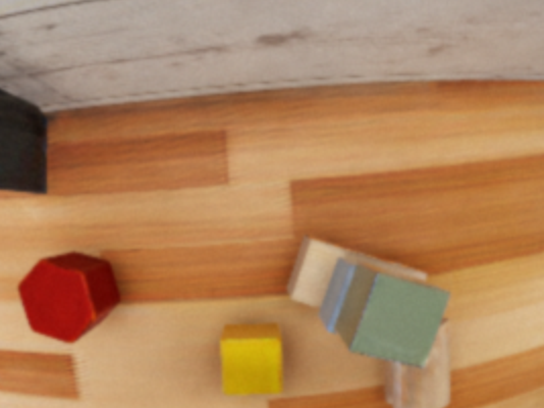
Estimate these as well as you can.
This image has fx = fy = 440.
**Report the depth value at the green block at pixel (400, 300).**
Roughly 146 mm.

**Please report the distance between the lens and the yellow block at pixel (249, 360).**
202 mm or so.

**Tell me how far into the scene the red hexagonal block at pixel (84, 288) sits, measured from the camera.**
Close to 188 mm.

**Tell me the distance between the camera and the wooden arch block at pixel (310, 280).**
Approximately 204 mm.

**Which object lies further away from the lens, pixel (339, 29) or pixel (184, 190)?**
Pixel (184, 190) is the more distant one.

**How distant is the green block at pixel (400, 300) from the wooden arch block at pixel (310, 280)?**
Roughly 64 mm in a straight line.

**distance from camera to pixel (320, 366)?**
That's 234 mm.

